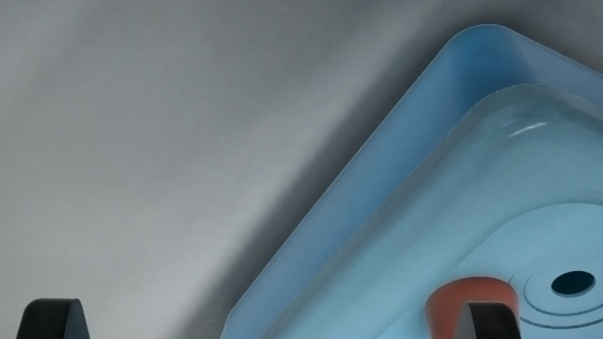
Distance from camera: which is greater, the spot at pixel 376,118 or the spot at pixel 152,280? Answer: the spot at pixel 152,280
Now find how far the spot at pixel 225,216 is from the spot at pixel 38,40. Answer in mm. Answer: 119 mm
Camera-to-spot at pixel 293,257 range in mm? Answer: 362 mm
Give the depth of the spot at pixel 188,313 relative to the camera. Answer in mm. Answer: 435 mm
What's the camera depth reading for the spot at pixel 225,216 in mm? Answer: 385 mm
